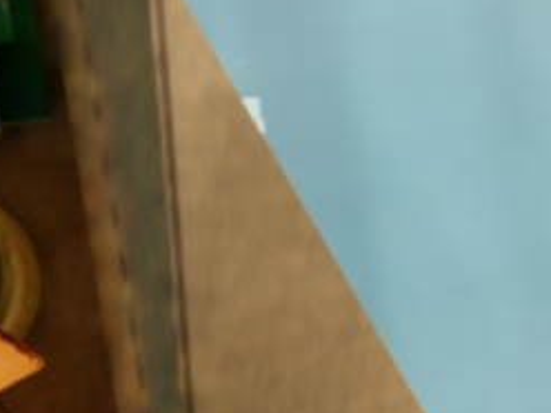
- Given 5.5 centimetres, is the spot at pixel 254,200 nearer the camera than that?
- Nope
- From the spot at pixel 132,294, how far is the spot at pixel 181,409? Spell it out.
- Three centimetres
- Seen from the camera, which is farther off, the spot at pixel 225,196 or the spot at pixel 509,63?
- The spot at pixel 509,63
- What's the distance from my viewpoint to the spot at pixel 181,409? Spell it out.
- Fourteen centimetres
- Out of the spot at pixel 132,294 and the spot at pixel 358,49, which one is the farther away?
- The spot at pixel 358,49
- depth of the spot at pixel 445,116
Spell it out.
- Thirty-three centimetres
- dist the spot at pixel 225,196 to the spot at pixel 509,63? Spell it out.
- Twenty-two centimetres
